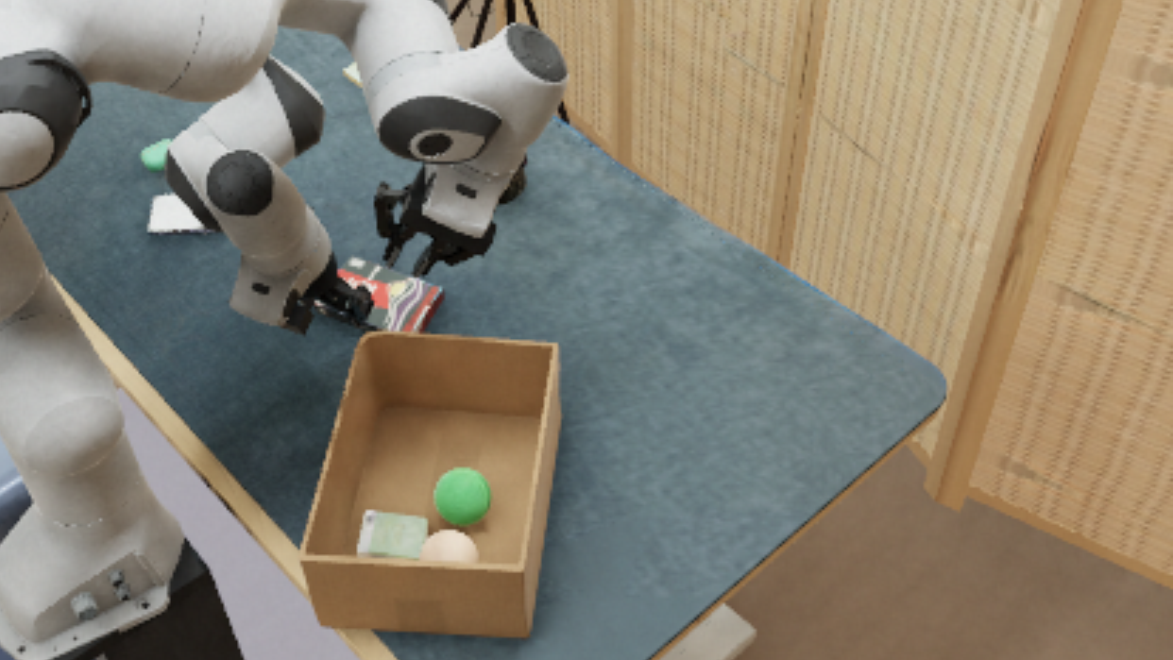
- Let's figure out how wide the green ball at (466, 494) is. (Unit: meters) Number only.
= 0.06
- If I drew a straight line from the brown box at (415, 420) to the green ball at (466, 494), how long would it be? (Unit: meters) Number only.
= 0.17
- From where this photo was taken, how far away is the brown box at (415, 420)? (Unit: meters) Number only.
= 1.66
